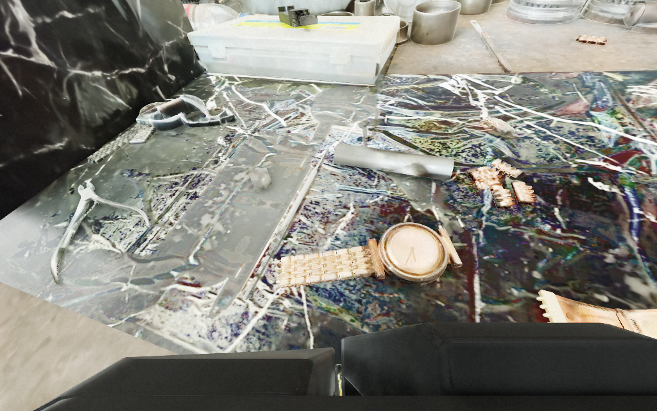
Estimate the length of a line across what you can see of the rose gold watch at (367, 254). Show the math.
Physical span: about 10.2 cm
Opposite edges: (295, 255), (457, 254)
Apparent span = sqrt((457 - 295)^2 + (255 - 254)^2) = 162 px
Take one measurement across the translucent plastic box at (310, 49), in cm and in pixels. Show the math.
Physical span: about 26.9 cm
Opposite edges: (195, 49), (391, 50)
Apparent span = sqrt((391 - 195)^2 + (50 - 49)^2) = 196 px
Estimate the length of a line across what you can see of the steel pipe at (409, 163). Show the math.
Physical span: about 9.3 cm
Opposite edges: (334, 151), (452, 170)
Apparent span = sqrt((452 - 334)^2 + (170 - 151)^2) = 120 px
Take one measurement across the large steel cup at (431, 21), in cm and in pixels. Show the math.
Physical span: about 6.3 cm
Opposite edges: (412, 19), (456, 25)
Apparent span = sqrt((456 - 412)^2 + (25 - 19)^2) = 44 px
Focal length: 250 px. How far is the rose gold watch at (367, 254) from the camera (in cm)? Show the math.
Distance = focal length * physical span / apparent span = 250 * 10.2 / 162 = 15.7 cm
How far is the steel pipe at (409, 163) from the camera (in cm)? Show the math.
Distance = focal length * physical span / apparent span = 250 * 9.3 / 120 = 19.4 cm
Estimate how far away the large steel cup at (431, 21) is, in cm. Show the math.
Distance = focal length * physical span / apparent span = 250 * 6.3 / 44 = 35.8 cm
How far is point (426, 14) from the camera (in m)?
0.346
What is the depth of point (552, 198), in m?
0.175
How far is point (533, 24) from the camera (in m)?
0.383
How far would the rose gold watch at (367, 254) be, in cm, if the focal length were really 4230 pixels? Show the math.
Distance = focal length * physical span / apparent span = 4230 * 10.2 / 162 = 266.3 cm
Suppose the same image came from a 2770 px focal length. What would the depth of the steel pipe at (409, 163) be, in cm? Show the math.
Distance = focal length * physical span / apparent span = 2770 * 9.3 / 120 = 214.7 cm
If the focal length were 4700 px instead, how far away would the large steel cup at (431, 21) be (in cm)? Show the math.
Distance = focal length * physical span / apparent span = 4700 * 6.3 / 44 = 673.0 cm
